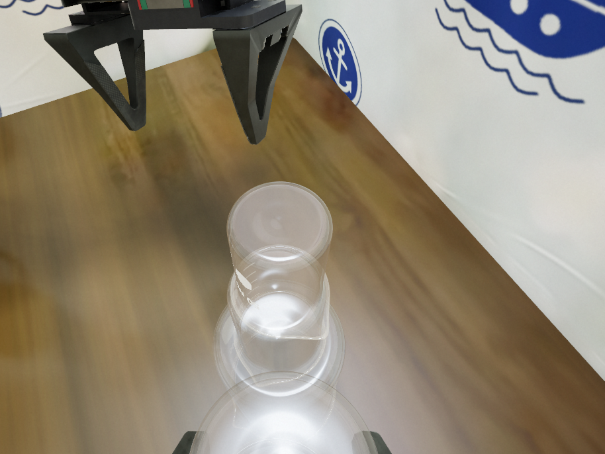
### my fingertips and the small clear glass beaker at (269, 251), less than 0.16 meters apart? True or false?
true

